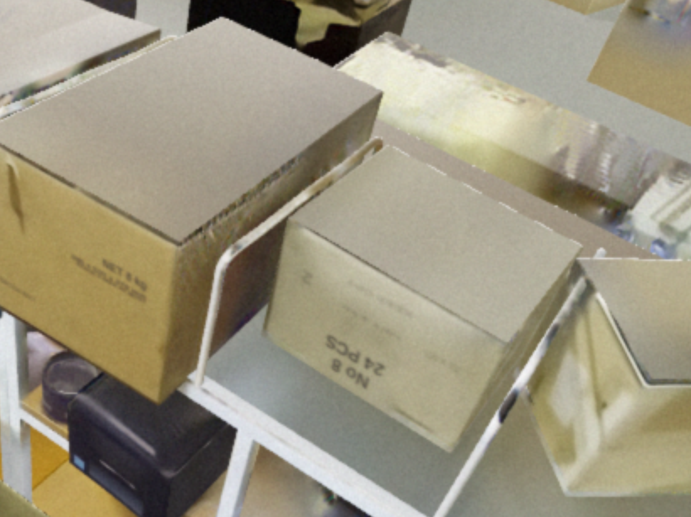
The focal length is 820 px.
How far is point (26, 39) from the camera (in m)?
1.229
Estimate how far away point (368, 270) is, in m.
1.025
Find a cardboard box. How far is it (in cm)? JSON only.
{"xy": [418, 287], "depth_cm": 100.8}
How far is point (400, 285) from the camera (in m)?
1.009
